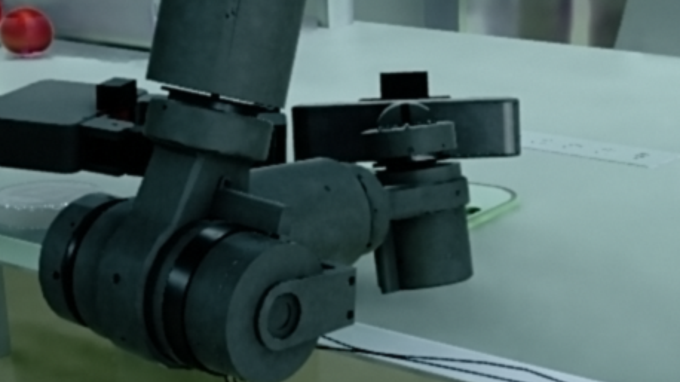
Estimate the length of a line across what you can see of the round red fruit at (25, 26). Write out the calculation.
Real size ≈ 7.0 cm
Endpoints: (25, 7), (25, 56)
Size in pixels = 56 - 7 = 49 px
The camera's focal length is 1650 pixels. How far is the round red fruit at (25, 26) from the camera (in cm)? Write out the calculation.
Distance = focal length × real size / size in pixels = 1650 × 7.0 / 49 = 235.7 cm
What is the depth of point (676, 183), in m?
1.668
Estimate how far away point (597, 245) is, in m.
1.457
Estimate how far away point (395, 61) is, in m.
2.342
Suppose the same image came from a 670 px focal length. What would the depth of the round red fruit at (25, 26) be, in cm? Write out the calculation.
Distance = focal length × real size / size in pixels = 670 × 7.0 / 49 = 95.7 cm
